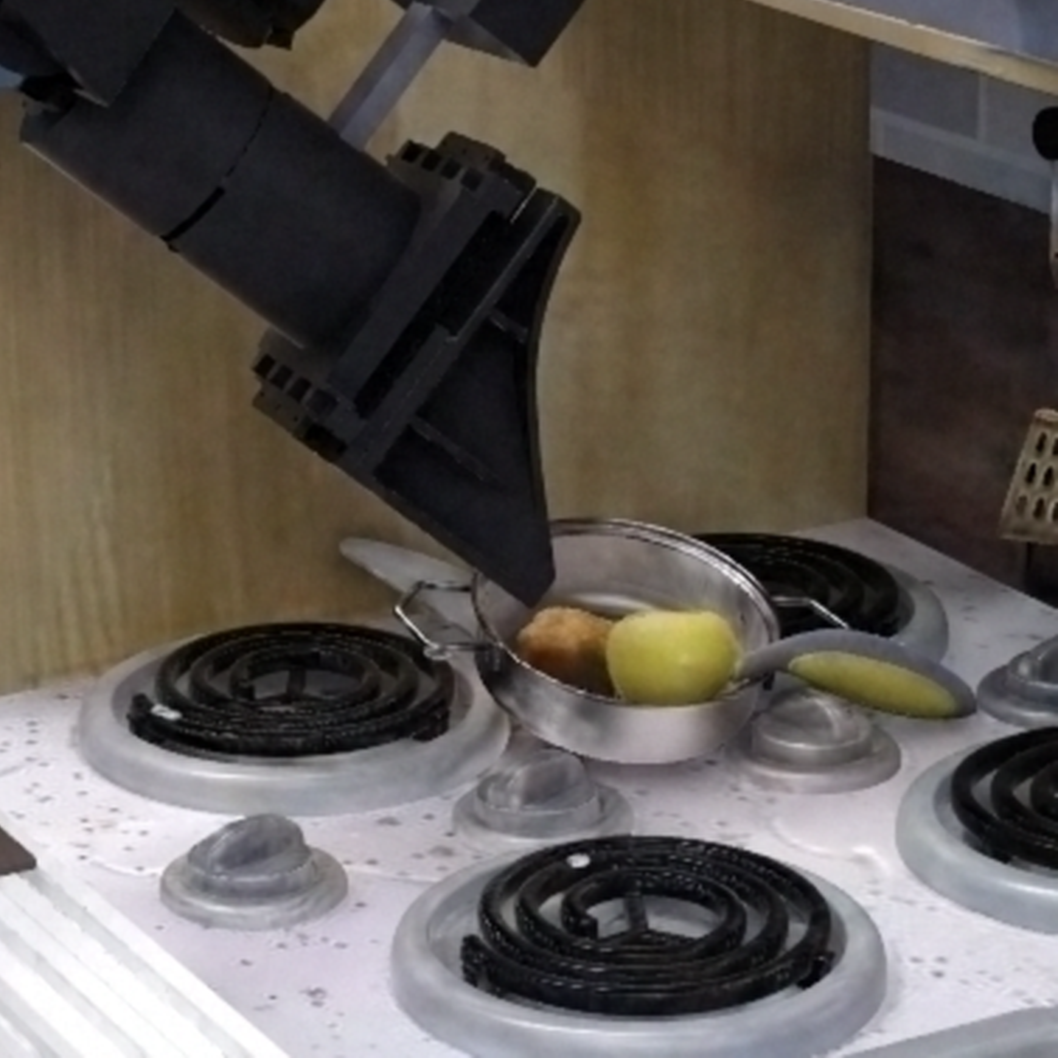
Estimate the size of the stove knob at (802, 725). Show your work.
True size ≈ 3.6 cm
Endpoints: (752, 725), (872, 725)
Size in pixels = 872 − 752 = 120 px
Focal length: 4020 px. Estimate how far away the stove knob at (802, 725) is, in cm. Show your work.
Distance = focal length × true size ÷ size in pixels = 4020 × 3.6 ÷ 120 = 120.6 cm
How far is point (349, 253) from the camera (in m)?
1.143
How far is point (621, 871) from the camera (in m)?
1.111
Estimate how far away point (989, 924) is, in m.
1.114
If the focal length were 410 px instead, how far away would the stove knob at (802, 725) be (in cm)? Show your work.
Distance = focal length × true size ÷ size in pixels = 410 × 3.6 ÷ 120 = 12.3 cm
